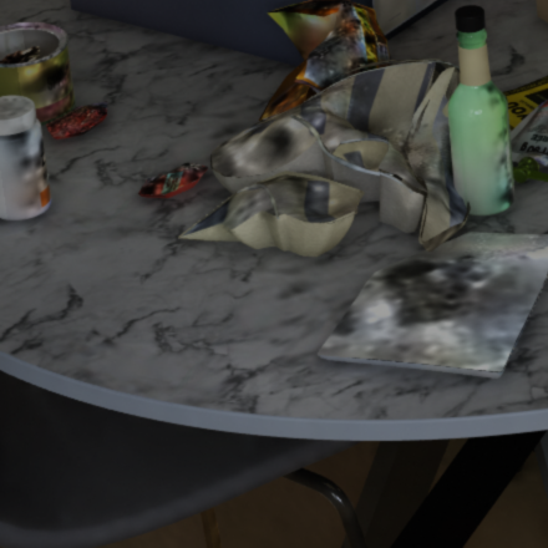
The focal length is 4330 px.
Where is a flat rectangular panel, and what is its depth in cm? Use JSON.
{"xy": [493, 299], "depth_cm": 341.7}
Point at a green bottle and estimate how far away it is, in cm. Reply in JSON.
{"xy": [480, 173], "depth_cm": 355.4}
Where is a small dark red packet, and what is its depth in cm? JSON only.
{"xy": [99, 112], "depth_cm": 377.0}
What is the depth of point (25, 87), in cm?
375.2
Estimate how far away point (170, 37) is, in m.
3.916
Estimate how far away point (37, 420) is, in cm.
392.4
